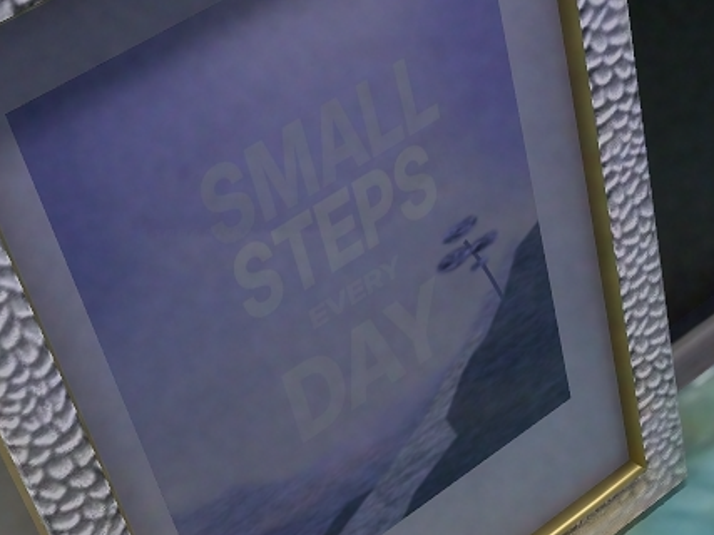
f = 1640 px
(1) Judging by depth only, is pixel x=276, y=116 nearer to the viewer than pixel x=632, y=229?
Solution: Yes
(2) How far is pixel x=617, y=111 from me, looking through this camera? Spell it out.
Solution: Five hundred fifty-three millimetres
(3) Guess how far pixel x=278, y=495 is from the lens. Spell it out.
Solution: Five hundred forty millimetres
(4) How far apart, point to point, are pixel x=106, y=266 and pixel x=278, y=495? Spell it out.
Solution: One hundred sixteen millimetres
(5) Tell me the distance from the camera to pixel x=624, y=164. Spell it out.
Solution: Five hundred sixty-six millimetres
(6) In three-dimensional space, how far apart are pixel x=121, y=253 and pixel x=276, y=116? Spell it out.
Solution: Sixty millimetres
(7) Give me the range from the camera to pixel x=106, y=266. Spell it out.
Solution: Four hundred sixty-three millimetres
